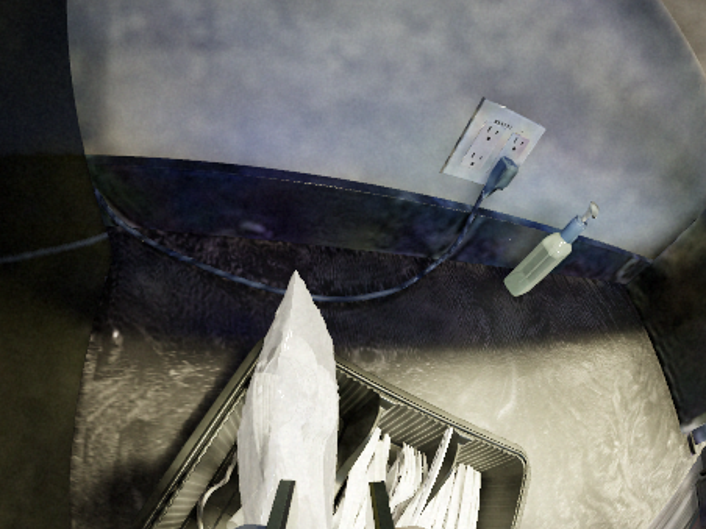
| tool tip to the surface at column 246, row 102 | 0.33 meters. |
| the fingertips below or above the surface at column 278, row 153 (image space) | Below. |
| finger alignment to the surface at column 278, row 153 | 0.06 meters to the left and 0.22 meters up. |
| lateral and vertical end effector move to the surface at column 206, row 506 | 0.12 meters to the left and 0.12 meters down. |
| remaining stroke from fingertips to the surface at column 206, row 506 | 0.11 meters. |
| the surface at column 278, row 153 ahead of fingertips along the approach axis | 0.24 meters. |
